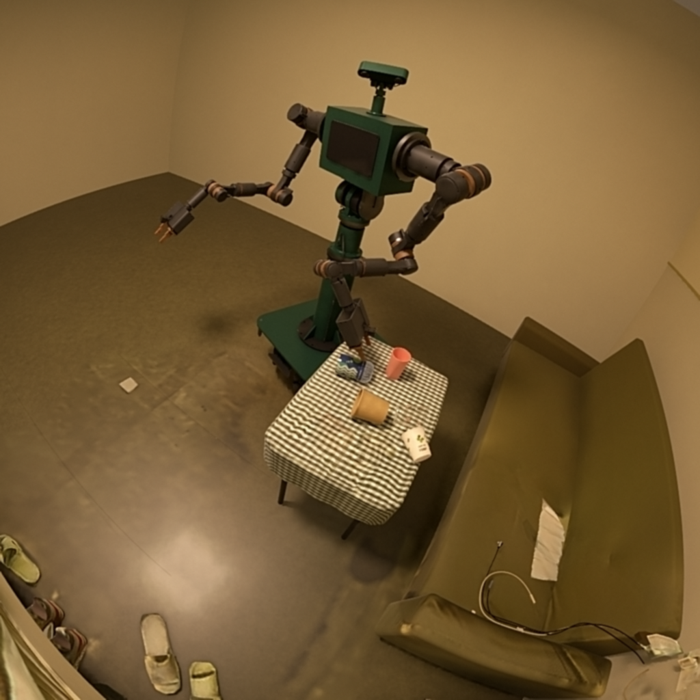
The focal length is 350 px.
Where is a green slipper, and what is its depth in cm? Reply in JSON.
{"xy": [14, 559], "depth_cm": 69.4}
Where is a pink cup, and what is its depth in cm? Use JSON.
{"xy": [402, 355], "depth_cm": 118.0}
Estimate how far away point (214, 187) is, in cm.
116.8
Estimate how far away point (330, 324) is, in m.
1.528
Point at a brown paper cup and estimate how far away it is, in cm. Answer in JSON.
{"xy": [371, 407], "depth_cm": 98.7}
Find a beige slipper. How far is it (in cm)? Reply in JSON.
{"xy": [160, 662], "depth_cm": 64.6}
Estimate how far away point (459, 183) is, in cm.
80.7
